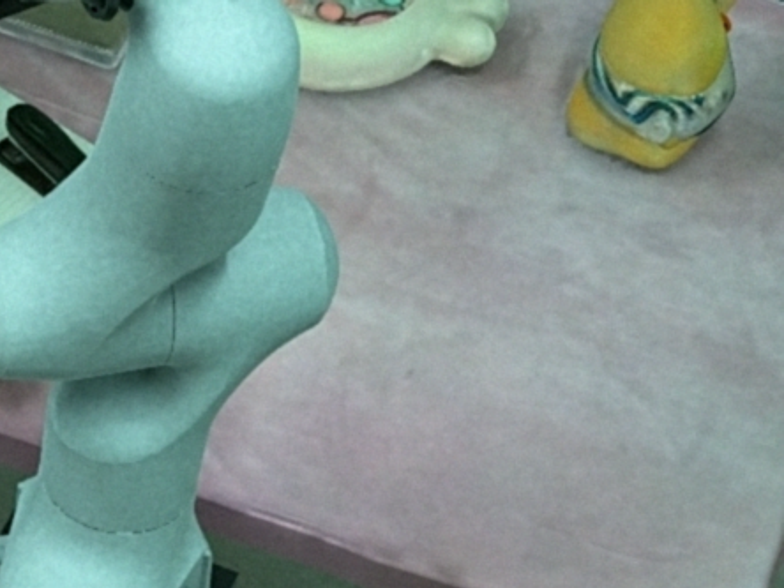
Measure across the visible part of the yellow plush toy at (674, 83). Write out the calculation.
True size ~ 12.5 cm
Endpoints: (577, 83), (734, 83)
Apparent size = 734 - 577 = 157 px
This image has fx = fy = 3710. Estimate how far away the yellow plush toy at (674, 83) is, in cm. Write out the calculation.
Distance from the camera = focal length * true size / apparent size = 3710 * 12.5 / 157 = 295.4 cm
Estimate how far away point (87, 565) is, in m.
2.55
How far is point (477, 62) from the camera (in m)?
3.05
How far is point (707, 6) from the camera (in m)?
2.95
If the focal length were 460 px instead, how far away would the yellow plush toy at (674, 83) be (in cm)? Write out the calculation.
Distance from the camera = focal length * true size / apparent size = 460 * 12.5 / 157 = 36.6 cm
